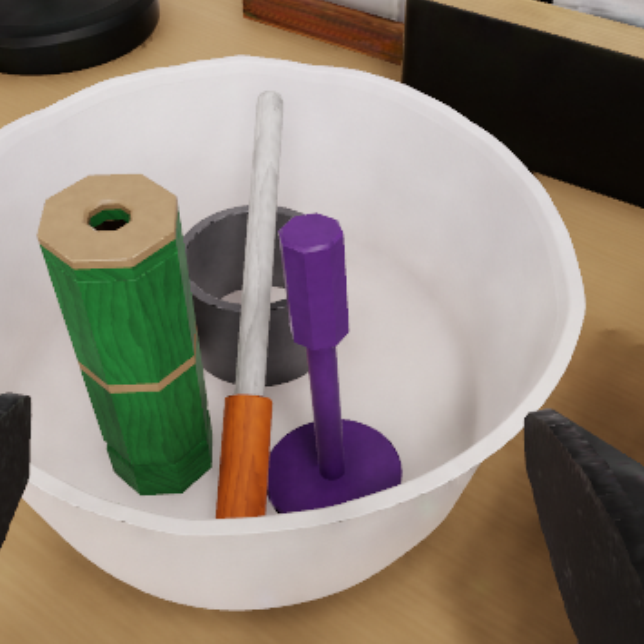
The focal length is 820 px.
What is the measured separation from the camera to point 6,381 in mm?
332

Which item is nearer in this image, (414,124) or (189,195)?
(414,124)

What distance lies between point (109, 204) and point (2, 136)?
10.6cm

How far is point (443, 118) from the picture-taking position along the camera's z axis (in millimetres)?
341

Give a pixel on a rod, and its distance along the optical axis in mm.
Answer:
(249, 419), 291 mm

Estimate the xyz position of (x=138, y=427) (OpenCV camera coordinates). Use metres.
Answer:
(-0.063, 0.036, 0.280)

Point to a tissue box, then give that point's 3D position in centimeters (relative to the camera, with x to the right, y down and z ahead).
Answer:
(592, 127), at (14.0, -10.0, 43.1)

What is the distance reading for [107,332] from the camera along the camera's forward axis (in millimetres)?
245

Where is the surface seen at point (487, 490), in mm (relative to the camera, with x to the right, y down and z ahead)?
(65, 66, 322)

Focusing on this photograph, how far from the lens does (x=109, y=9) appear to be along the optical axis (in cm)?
53.9

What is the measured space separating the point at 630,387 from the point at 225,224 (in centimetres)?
19.0

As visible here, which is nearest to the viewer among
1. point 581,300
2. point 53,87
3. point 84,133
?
point 581,300

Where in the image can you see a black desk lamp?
(80, 2)

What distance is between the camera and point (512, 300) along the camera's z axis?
31.2 cm

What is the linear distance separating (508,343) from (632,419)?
0.273 ft

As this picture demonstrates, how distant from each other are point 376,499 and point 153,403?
90mm

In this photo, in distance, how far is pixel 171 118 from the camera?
0.37 metres

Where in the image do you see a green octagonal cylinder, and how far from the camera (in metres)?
(124,234), 0.231 metres

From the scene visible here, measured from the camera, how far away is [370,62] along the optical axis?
1.816ft

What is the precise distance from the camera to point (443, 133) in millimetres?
343

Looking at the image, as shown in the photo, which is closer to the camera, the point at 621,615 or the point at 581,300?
the point at 621,615

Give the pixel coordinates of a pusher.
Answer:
(325, 448)
